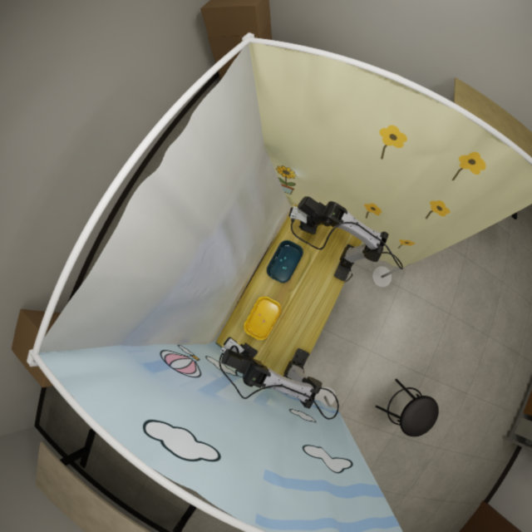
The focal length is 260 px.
Between the dark teal storage box located at <281, 275> and the yellow storage box located at <270, 312>, the distance is 0.20 m.
To fit around the yellow storage box located at <270, 312>, the fingers should spread 0.14 m.
The longest side of the yellow storage box located at <270, 312> is approximately 0.22 m.
